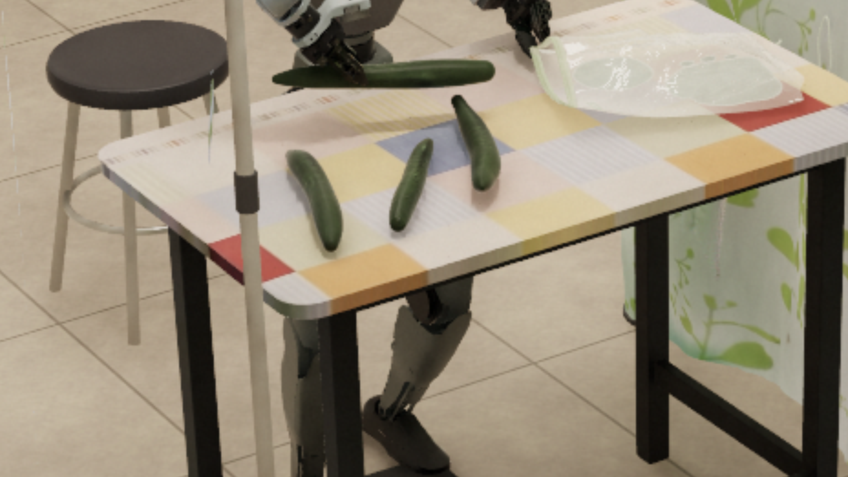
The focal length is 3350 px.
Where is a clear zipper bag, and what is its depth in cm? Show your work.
Location: (711, 68)
Edge pixels: (535, 72), (798, 72)
Apparent span = 798 - 535 = 263 px
True span ≈ 37.4 cm
Depth = focal length * true span / apparent span = 3350 * 37.4 / 263 = 476.4 cm
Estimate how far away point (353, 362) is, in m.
4.38
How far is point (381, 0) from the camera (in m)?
4.87
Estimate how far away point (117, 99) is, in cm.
559.5
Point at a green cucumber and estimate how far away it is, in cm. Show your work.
Location: (432, 77)
Edge pixels: (274, 82), (495, 70)
Apparent span = sqrt((495 - 274)^2 + (82 - 70)^2) = 221 px
True span ≈ 30.9 cm
Depth = focal length * true span / apparent span = 3350 * 30.9 / 221 = 468.4 cm
